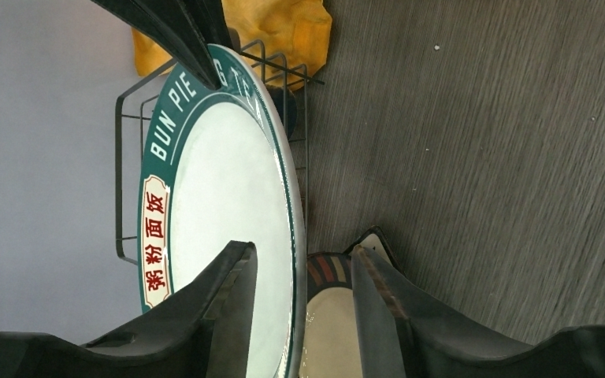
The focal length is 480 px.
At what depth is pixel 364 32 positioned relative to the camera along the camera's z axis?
0.450 metres

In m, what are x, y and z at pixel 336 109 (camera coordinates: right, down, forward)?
(0.035, -0.081, 0.483)

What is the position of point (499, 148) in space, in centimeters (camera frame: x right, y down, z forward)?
(13.8, -2.8, 33.4)

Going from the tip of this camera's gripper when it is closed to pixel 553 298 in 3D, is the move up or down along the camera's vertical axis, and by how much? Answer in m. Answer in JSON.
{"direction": "down", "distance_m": 0.054}

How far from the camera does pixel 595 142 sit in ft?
0.924

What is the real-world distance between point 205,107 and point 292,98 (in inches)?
9.55

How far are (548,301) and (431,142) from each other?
0.145 m

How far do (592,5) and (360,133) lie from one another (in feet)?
0.701

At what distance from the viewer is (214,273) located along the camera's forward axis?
11.5 centimetres

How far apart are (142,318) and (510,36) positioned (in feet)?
1.058

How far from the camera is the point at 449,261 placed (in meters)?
0.367

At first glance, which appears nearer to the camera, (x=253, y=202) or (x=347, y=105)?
(x=253, y=202)

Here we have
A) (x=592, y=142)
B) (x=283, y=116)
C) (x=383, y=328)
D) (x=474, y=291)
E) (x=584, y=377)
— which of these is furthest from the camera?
(x=283, y=116)

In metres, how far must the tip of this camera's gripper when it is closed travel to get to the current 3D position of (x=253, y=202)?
0.077

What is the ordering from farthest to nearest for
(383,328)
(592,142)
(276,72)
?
1. (276,72)
2. (592,142)
3. (383,328)

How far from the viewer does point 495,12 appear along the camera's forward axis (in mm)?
336

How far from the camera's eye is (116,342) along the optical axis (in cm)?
7.7

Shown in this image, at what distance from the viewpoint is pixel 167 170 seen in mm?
301

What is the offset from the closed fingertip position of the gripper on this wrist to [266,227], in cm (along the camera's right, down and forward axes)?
(-1.6, 0.1, 6.0)

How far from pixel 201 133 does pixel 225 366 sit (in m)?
0.184

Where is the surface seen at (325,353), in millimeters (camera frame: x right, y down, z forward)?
(23, 160, 462)

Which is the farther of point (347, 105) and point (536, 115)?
point (347, 105)

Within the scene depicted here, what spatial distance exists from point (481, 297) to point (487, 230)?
0.049 m

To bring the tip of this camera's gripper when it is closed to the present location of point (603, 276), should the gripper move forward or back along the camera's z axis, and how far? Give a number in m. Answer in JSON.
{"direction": "forward", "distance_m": 0.133}

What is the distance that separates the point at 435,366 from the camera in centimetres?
7.4

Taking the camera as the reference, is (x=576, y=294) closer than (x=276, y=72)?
Yes

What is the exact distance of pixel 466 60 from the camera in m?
0.356
